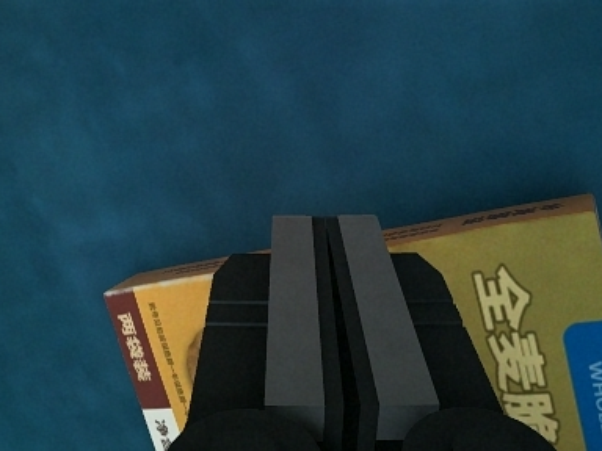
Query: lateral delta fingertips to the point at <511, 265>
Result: 5.2 centimetres right.
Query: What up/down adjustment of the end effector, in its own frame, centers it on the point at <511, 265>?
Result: 3.6 centimetres down.
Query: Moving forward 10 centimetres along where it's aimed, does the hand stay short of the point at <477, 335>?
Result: Nope.
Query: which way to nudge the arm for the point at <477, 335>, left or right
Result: Right.
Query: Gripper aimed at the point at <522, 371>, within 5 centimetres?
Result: Nope.
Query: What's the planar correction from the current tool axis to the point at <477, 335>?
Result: 4.6 centimetres right; 5.7 centimetres down.
